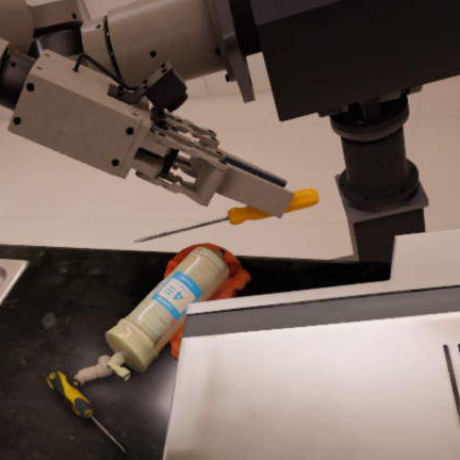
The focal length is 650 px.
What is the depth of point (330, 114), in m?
1.03
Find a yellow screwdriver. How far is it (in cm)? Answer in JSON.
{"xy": [237, 214], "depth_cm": 46.7}
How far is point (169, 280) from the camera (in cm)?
78.5
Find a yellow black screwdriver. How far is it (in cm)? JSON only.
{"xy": [56, 382], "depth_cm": 77.3}
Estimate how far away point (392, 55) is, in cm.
81.9
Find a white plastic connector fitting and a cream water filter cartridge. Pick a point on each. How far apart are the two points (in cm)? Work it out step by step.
White plastic connector fitting: pixel (92, 375), depth ≈ 77.8 cm
Cream water filter cartridge: pixel (168, 307), depth ≈ 76.2 cm
Offset across the image ≈ 12.4 cm
Depth offset = 77.8 - 76.2 = 1.6 cm
Total distance = √(offset across the image² + depth offset²) = √(12.4² + 1.6²) = 12.5 cm
